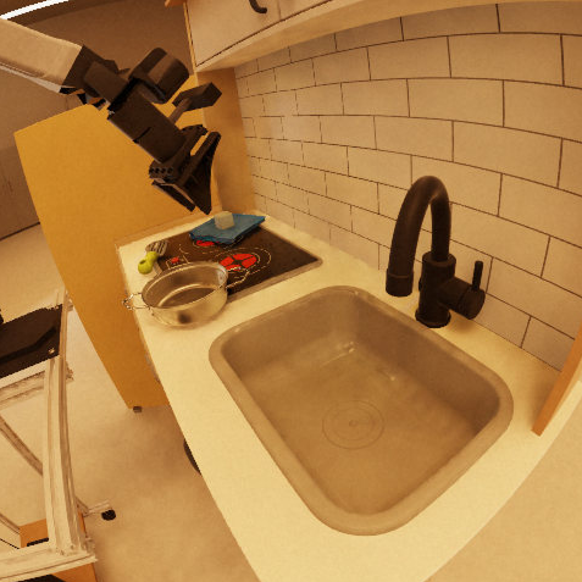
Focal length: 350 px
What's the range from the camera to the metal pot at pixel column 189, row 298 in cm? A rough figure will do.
41 centimeters
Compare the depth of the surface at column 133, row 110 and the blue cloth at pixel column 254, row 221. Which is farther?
The blue cloth at pixel column 254, row 221
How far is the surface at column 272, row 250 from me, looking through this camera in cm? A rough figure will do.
50 centimeters
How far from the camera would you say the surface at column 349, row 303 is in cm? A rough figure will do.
39 centimeters
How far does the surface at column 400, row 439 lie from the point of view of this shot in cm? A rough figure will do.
29 centimeters
